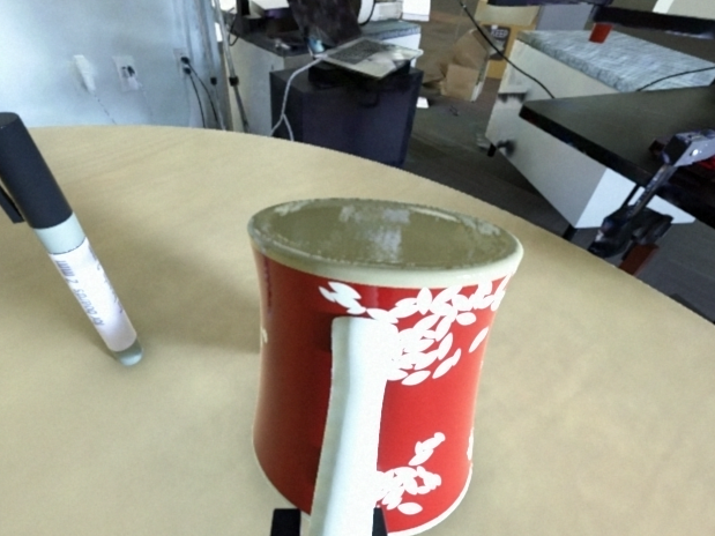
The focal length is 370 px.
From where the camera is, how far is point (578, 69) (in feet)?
4.351

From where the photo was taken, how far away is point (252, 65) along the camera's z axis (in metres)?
1.360

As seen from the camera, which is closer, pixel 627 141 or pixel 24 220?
pixel 24 220

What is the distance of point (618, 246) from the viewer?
0.398m

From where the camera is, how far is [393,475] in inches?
4.78

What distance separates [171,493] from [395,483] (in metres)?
0.102

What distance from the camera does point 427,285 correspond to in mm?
94

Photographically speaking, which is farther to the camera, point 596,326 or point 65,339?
point 596,326

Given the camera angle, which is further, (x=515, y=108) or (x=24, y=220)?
(x=515, y=108)

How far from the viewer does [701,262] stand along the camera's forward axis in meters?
1.511

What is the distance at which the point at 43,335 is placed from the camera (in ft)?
0.641

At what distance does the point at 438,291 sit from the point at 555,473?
14.3 centimetres

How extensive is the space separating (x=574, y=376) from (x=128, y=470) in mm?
231

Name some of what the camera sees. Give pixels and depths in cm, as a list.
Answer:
- red mug (384, 433): 11.6 cm
- open laptop (307, 5): 110.3 cm
- marker (68, 248): 12.9 cm

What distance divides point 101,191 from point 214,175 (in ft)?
0.320

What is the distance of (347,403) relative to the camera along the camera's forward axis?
3.50 inches

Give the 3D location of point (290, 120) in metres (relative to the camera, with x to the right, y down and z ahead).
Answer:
(-0.240, -0.507, 1.167)

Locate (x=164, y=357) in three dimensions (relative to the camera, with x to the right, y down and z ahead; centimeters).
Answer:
(-11.0, 4.8, 19.8)
